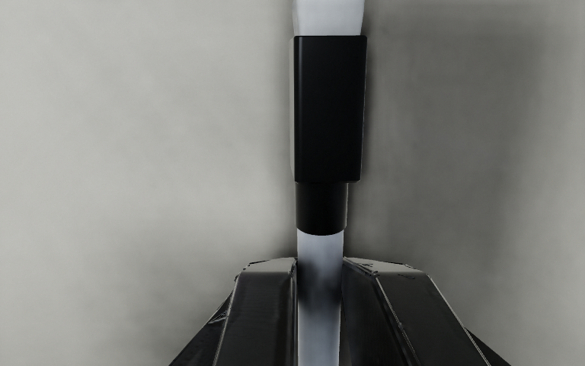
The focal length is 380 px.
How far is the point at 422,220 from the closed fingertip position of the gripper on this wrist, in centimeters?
2.5

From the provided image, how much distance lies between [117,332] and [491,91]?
0.094 metres

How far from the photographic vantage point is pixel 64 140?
73mm

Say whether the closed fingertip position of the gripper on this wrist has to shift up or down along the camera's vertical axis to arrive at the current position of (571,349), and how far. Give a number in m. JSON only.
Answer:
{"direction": "down", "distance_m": 0.023}

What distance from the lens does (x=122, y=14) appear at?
0.068 meters

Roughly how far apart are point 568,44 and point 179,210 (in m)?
0.084

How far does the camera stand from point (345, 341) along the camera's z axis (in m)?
0.090

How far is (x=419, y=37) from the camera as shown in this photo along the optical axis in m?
0.073

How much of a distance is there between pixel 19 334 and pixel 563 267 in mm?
123

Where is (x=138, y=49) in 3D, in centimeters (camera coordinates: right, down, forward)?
(-2.8, -2.4, 7.0)

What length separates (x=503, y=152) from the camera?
80 mm

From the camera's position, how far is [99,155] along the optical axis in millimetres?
75

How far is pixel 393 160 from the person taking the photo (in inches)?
3.11

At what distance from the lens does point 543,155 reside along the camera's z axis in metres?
0.081

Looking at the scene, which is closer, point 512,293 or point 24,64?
point 24,64

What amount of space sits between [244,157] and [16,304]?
58mm

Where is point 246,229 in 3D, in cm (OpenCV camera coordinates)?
(-1.0, 1.0, 8.1)

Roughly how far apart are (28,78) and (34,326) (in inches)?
2.07

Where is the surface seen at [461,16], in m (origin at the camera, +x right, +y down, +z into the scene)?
(0.032, -0.031, 0.072)

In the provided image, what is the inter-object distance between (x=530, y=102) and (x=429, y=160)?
2.3cm

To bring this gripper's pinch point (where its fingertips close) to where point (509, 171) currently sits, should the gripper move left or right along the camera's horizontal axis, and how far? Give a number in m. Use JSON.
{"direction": "right", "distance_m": 0.041}

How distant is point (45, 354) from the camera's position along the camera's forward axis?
8.6 centimetres

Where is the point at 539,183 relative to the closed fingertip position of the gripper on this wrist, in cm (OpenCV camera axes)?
(4.8, -1.8, 0.1)
